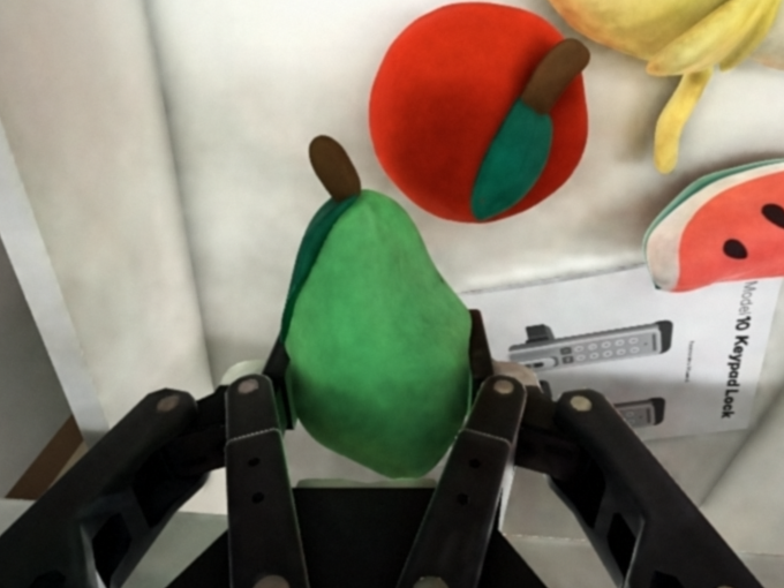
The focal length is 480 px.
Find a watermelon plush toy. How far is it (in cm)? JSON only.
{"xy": [767, 230], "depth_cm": 19.4}
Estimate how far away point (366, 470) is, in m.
0.354
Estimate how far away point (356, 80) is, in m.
0.211
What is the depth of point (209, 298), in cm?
27.4
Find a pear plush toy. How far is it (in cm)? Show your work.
Location: (391, 361)
Endpoints: (371, 469), (380, 192)
Size in pixels = √((380 − 371)² + (469 − 192)²) = 277 px
Real size ≈ 7.5 cm
Depth = focal length × real size ÷ size in pixels = 480 × 7.5 ÷ 277 = 13.0 cm
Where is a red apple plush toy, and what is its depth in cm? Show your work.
Location: (462, 104)
Endpoints: (475, 223), (481, 2)
Size in pixels = √((481 − 475)² + (223 − 2)²) = 221 px
Real size ≈ 7.1 cm
Depth = focal length × real size ÷ size in pixels = 480 × 7.1 ÷ 221 = 15.4 cm
